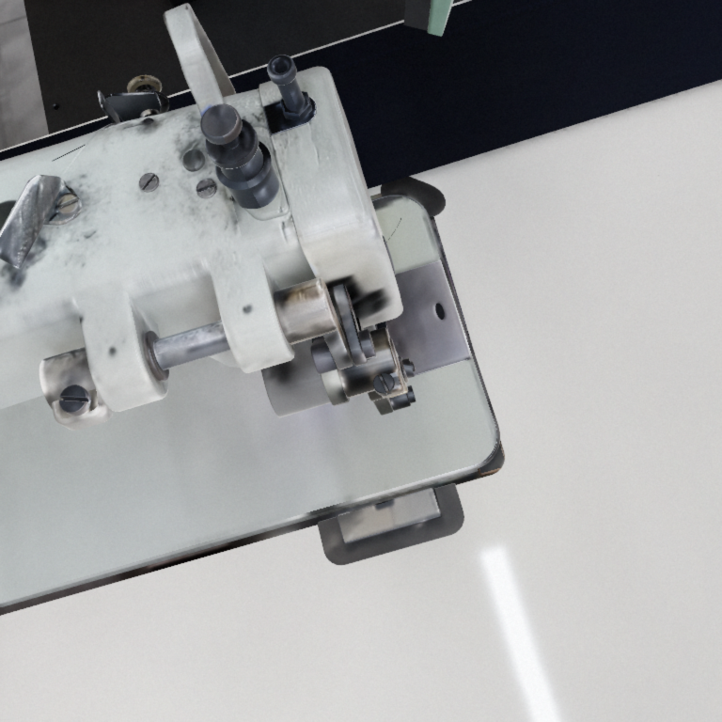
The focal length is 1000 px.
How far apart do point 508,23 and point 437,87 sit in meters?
0.062

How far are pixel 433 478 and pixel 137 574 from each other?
178 mm

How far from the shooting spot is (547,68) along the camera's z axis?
0.615 metres

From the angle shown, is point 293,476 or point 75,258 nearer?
point 75,258

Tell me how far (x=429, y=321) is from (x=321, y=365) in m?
0.195

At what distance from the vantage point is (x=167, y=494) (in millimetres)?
571

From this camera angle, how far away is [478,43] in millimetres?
628

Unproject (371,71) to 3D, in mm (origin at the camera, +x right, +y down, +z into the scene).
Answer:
(7, -184, 635)

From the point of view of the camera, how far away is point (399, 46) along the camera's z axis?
25.09 inches

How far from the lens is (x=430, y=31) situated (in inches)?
11.98

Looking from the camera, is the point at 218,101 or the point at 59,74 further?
the point at 59,74

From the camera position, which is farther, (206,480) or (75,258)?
(206,480)

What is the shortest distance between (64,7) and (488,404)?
3.084 ft

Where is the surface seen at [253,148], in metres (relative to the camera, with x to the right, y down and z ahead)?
(-0.036, -0.072, 0.336)

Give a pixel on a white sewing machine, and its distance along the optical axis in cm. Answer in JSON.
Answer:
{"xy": [233, 364], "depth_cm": 46.6}

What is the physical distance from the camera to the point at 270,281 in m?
0.373

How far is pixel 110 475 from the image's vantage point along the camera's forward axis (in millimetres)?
580

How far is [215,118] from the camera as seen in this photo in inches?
12.88
